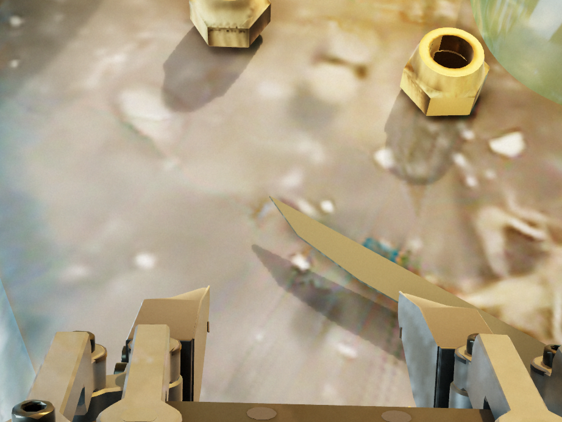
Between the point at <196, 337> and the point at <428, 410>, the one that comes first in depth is the point at <428, 410>.
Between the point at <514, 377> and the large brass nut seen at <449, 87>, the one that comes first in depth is the point at <514, 377>.
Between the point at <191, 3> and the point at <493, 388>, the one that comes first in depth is the point at <493, 388>.
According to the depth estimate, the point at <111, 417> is twelve centimetres from the camera.
